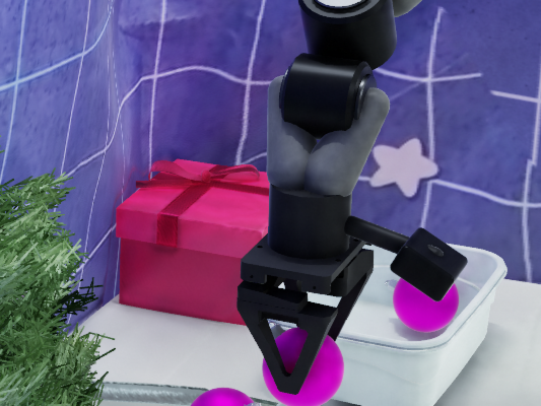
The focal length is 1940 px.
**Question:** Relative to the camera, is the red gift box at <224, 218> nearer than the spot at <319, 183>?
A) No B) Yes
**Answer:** A) No

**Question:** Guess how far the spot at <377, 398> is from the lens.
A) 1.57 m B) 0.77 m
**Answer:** A) 1.57 m

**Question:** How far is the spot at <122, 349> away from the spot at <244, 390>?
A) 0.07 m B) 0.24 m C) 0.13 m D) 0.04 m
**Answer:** C) 0.13 m

